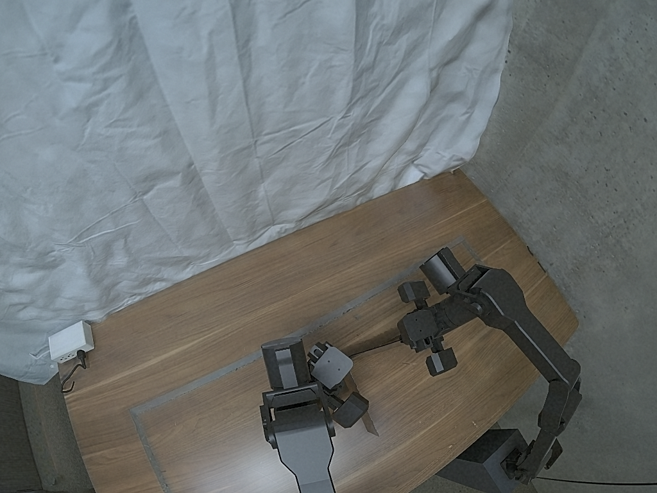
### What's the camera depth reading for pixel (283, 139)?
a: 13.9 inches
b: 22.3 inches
b

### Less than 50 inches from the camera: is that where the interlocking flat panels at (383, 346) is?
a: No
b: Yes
b

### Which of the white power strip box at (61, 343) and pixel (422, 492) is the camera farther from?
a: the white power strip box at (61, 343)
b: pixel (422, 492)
b

